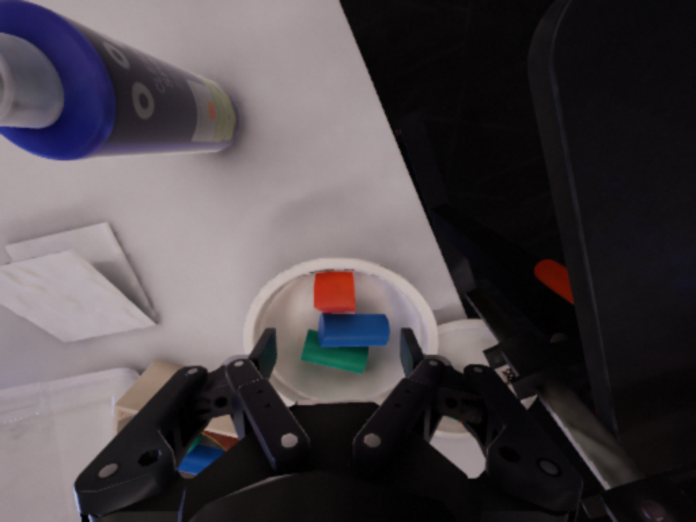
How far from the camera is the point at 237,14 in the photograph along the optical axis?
210mm

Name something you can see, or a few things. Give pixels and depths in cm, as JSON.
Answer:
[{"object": "folded white paper", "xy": [55, 287], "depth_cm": 25.4}, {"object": "blue block", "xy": [379, 333], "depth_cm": 26.2}, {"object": "red block", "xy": [328, 287], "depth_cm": 21.5}, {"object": "blue spray bottle", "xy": [44, 59], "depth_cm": 9.9}, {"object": "green block", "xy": [336, 358], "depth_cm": 26.9}]

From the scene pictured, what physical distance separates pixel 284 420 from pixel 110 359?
0.328 metres

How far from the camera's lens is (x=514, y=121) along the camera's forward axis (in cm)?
90.6

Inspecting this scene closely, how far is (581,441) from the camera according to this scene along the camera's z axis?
0.159m

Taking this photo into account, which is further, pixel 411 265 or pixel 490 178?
pixel 490 178

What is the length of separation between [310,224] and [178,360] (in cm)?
21.0

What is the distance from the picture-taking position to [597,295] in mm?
126

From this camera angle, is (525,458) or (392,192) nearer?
(525,458)

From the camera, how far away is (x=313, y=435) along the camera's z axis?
0.100 meters

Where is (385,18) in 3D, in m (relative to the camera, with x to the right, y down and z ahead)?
(0.102, -0.663, 0.821)

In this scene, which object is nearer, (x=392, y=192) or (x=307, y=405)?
(x=307, y=405)

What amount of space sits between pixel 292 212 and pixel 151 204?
0.403 feet

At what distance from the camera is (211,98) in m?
0.188

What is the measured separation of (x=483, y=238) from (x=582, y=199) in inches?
19.93

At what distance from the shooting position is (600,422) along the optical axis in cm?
16.2

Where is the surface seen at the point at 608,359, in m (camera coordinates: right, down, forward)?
(0.119, 0.045, 0.137)

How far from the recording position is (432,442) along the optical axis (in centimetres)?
35.6
